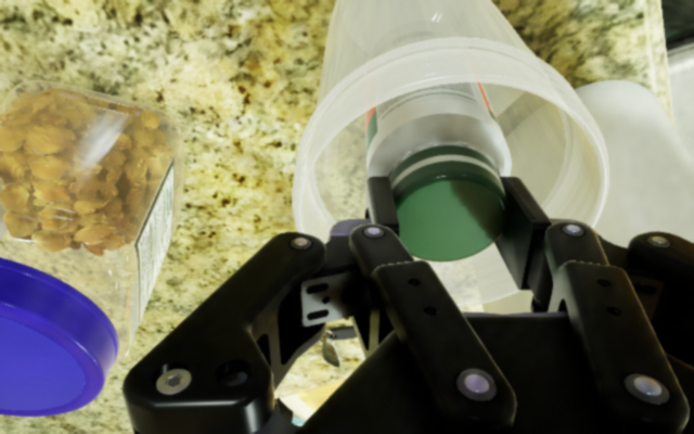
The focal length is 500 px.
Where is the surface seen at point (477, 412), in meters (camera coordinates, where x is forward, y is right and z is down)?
(0.071, 0.019, 0.028)

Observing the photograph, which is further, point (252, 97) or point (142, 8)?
point (252, 97)

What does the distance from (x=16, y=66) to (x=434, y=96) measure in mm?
298

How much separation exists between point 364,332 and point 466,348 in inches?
1.86

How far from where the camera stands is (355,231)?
5.01 inches

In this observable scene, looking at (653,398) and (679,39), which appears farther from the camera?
(679,39)

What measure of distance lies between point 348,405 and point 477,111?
4.55 inches

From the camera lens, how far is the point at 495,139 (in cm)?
16.4

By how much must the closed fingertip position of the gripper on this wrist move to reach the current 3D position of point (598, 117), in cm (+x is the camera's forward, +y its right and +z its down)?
(14.0, 12.5, -5.6)

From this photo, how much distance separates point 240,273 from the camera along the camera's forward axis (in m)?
0.108

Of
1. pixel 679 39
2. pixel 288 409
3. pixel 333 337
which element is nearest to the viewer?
pixel 333 337

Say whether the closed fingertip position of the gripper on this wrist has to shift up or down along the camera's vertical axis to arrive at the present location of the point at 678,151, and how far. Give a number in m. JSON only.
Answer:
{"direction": "up", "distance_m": 0.033}

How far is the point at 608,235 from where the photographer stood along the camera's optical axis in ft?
0.877

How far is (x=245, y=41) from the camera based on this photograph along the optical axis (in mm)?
315

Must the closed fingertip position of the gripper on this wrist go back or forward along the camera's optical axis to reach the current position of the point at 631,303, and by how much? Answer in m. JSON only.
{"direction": "back", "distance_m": 0.081}

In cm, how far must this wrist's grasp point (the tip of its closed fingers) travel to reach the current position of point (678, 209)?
16.4

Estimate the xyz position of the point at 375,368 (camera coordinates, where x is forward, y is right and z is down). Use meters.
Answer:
(0.087, 0.005, 0.026)

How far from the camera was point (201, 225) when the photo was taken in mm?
422

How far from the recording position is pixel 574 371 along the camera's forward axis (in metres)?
0.086

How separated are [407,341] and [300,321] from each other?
0.146 ft

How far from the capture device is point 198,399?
7.8cm

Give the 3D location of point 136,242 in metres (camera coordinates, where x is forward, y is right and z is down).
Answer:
(0.275, -0.116, 0.014)

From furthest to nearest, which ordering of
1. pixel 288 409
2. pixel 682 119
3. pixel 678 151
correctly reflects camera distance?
pixel 288 409, pixel 682 119, pixel 678 151

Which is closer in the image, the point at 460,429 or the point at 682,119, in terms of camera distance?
the point at 460,429

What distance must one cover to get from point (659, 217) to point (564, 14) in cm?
13.4

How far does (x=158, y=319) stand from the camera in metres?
0.511
